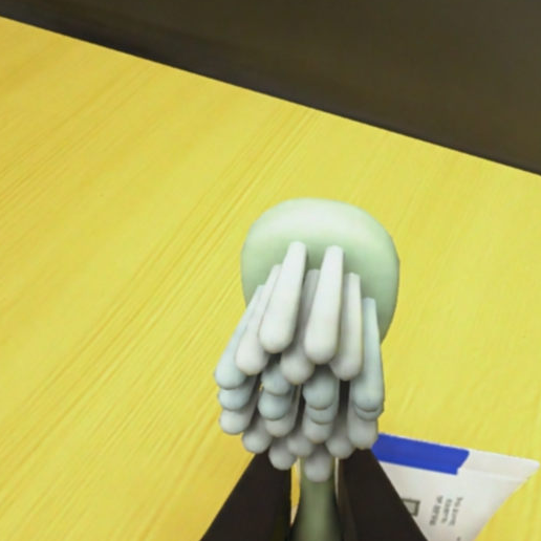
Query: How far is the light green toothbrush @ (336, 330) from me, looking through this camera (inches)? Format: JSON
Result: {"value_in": 1.9}
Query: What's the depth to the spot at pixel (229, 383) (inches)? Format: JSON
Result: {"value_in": 2.1}
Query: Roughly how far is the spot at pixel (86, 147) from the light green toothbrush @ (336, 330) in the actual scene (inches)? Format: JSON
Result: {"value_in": 18.9}
